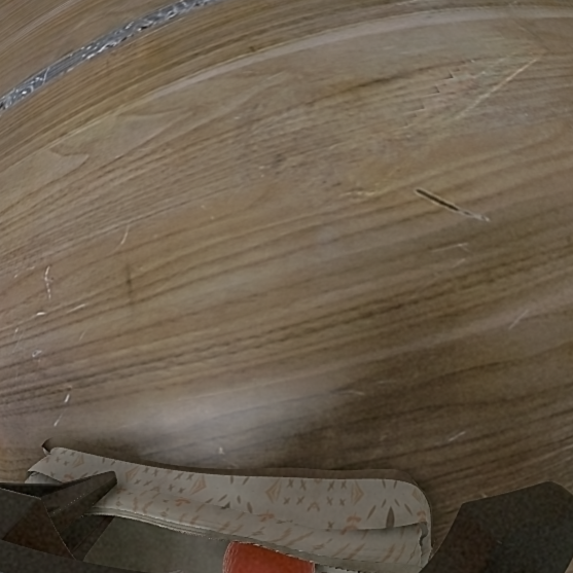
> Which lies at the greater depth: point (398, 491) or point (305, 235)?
point (305, 235)
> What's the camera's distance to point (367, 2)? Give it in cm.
20
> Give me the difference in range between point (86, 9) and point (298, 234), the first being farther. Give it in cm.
6
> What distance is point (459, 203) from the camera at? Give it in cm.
17
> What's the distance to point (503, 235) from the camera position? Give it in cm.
16
